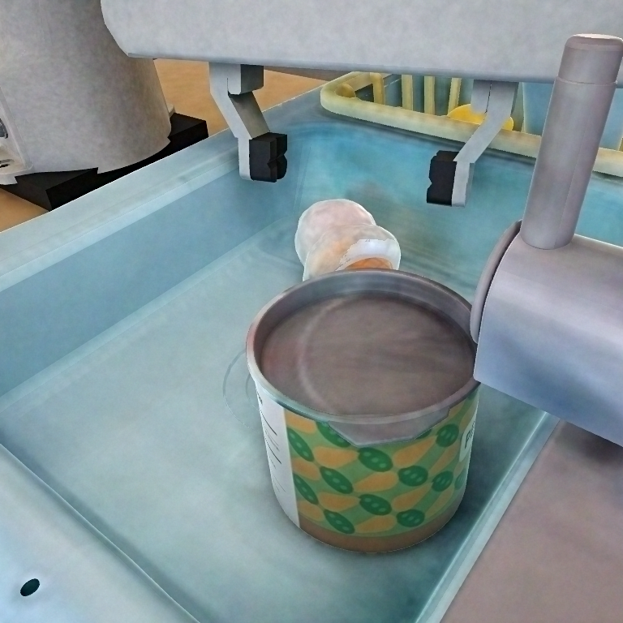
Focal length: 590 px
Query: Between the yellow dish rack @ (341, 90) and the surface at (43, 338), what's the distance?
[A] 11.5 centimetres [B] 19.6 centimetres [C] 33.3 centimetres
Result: [B] 19.6 centimetres
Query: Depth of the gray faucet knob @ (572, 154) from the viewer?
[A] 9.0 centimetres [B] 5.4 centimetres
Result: [A] 9.0 centimetres
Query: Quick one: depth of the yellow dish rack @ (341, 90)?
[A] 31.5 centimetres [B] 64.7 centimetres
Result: [A] 31.5 centimetres
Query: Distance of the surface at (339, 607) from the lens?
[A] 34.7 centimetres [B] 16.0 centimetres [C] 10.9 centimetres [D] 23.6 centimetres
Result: [B] 16.0 centimetres
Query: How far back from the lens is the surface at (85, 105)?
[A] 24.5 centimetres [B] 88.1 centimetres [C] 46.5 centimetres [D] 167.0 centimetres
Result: [C] 46.5 centimetres
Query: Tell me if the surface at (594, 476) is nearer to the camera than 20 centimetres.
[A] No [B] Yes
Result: [B] Yes
